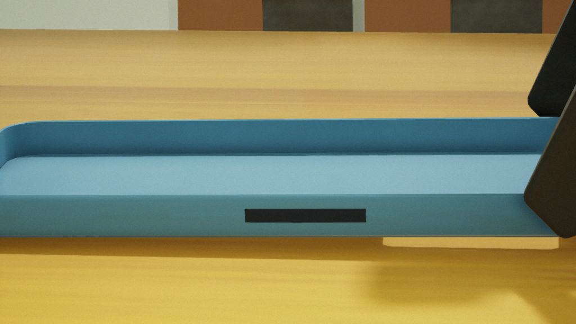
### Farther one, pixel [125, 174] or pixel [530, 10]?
Pixel [530, 10]

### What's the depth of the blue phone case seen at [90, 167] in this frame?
Roughly 0.581 m

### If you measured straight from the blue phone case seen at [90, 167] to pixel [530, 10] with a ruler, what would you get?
Roughly 0.487 m

